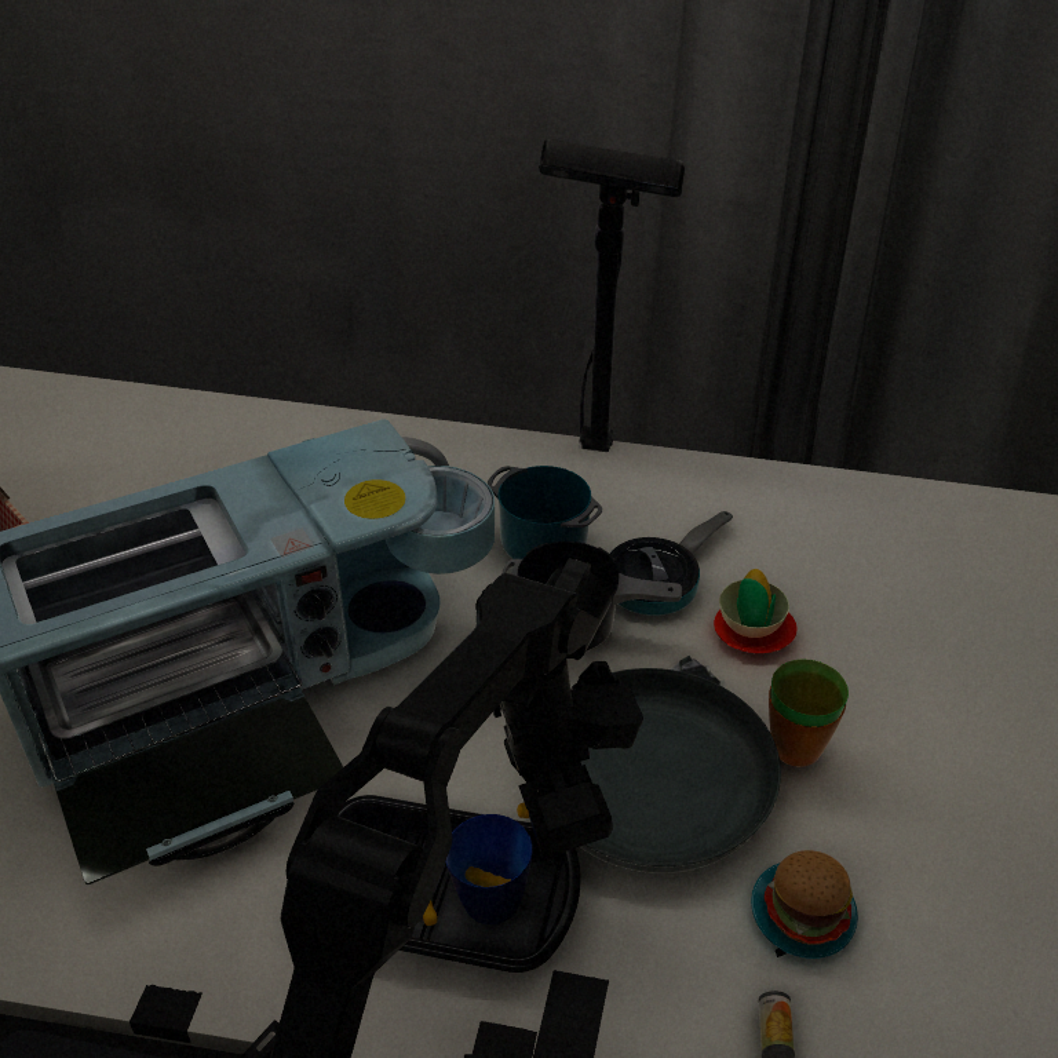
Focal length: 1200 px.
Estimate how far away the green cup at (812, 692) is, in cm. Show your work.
True span ≈ 7.8 cm
Opposite edges: (771, 692), (848, 692)
Span in pixels = 848 - 771 = 77 px
Distance = focal length · true span / span in pixels = 1200 · 7.8 / 77 = 121.6 cm
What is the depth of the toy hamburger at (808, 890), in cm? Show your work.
True span ≈ 8.2 cm
Opposite edges: (808, 850), (808, 944)
Span in pixels = 944 - 850 = 94 px
Distance = focal length · true span / span in pixels = 1200 · 8.2 / 94 = 104.7 cm
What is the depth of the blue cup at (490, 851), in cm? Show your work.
True span ≈ 9.6 cm
Opposite edges: (474, 919), (499, 814)
Span in pixels = √((499 - 474)² + (919 - 814)²) = 108 px
Distance = focal length · true span / span in pixels = 1200 · 9.6 / 108 = 106.7 cm
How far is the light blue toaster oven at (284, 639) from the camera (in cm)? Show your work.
True span ≈ 45.1 cm
Opposite edges: (11, 721), (439, 594)
Span in pixels = √((439 - 11)² + (721 - 594)²) = 446 px
Distance = focal length · true span / span in pixels = 1200 · 45.1 / 446 = 121.3 cm
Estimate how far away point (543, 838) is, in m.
0.956
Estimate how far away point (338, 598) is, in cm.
121.7
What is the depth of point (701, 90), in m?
1.793
